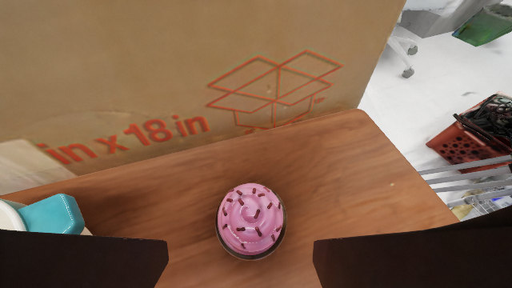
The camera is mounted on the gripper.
What's the left-right, up-down, front-back correction to get the jaws on pixel (95, 23)? Report lengths in cm. Number only. Positive means left and up and forward.
[10.3, 12.4, 6.2]
If the end effector should aim straight at the pink cupcake located at (250, 221), what in-plane move is needed? Report lengths in cm. Number only. Count left and up as positive.
[-0.4, 0.3]
How far above or below the gripper's pointing line does pixel (158, 94) sit in the in-hand camera? Report lengths in cm. Number only. Count up as positive.
7.9
Depth reading at the pink cupcake located at (250, 221)? Report lengths in cm. Number only.
10.1
